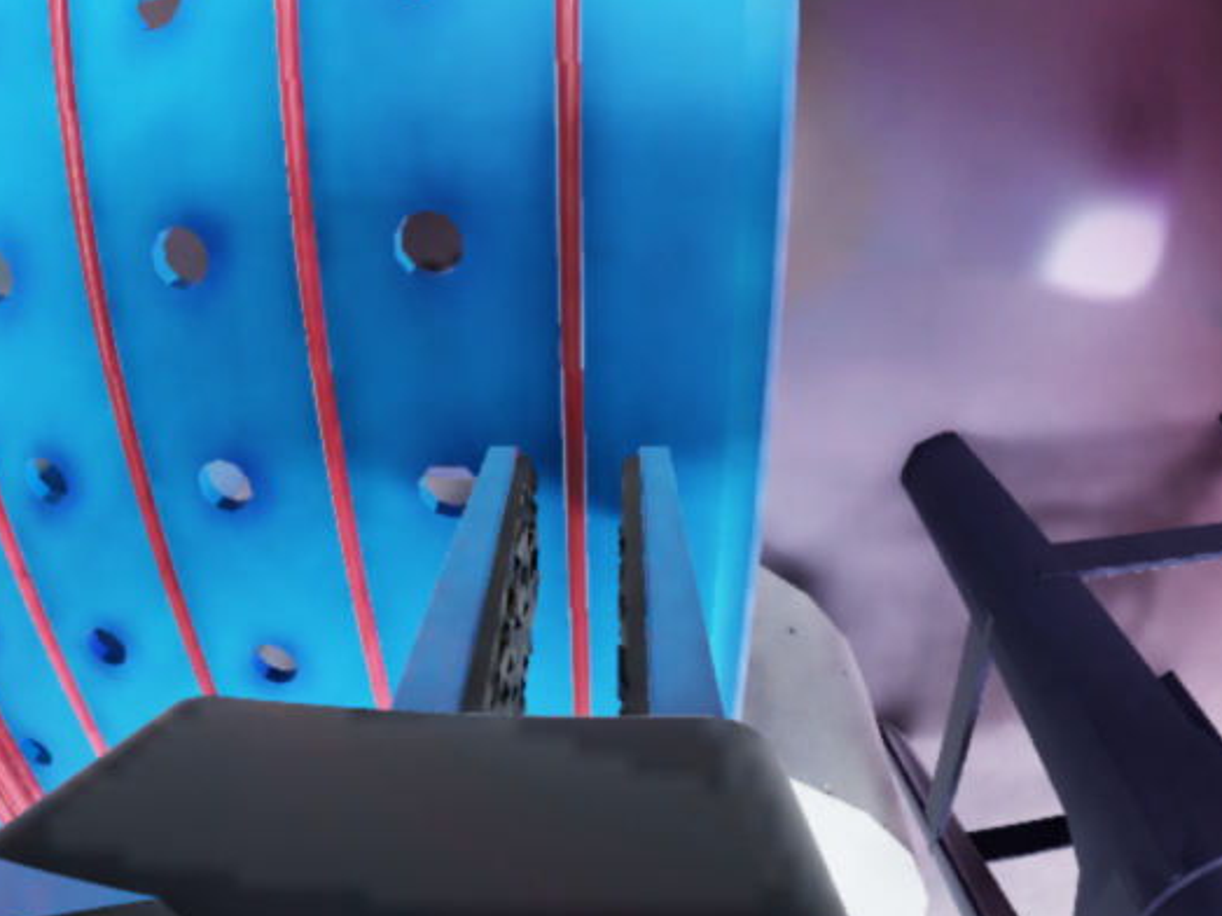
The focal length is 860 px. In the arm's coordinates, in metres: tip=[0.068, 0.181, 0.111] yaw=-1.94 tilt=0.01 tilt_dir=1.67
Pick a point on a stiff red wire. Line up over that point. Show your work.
Stiff red wire: pixel (157, 543)
Where the gripper would land: (583, 478)
Gap right in the image ≈ -0.081 m
Gap up in the image ≈ -0.014 m
Image right, in the arm's axes = (cos(yaw), sin(yaw)) = (cos(-1.94), sin(-1.94)) = (-0.361, -0.933)
Image up, in the arm's axes = (-sin(yaw), cos(yaw)) = (0.933, -0.361)
Move = gap right × image right + gap up × image up = -0.081 × (-0.361, -0.933) + (-0.014) × (0.933, -0.361) = (0.016, 0.081) m
Target = tip + move = (0.068, 0.181) + (0.016, 0.081) = (0.084, 0.262) m
Distance to move = √(0.016² + 0.081²) = 0.083 m
Lined up before the move (within 0.02 m)? 0.083 ≥ 0.02, so no
